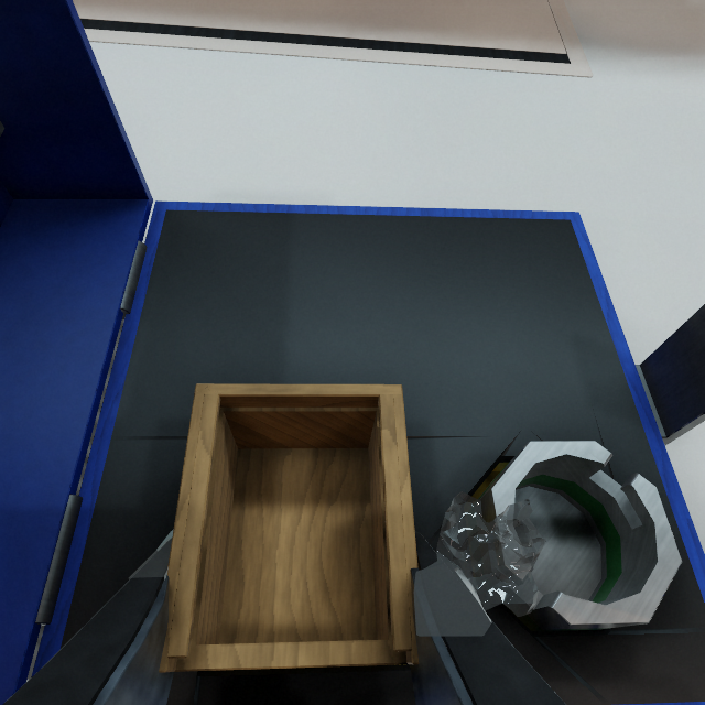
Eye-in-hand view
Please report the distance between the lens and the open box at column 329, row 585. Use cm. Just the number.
11.9

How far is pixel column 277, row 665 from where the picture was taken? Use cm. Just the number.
9.0

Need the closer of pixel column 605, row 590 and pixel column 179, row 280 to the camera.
pixel column 605, row 590

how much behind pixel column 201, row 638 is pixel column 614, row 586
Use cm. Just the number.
3.1

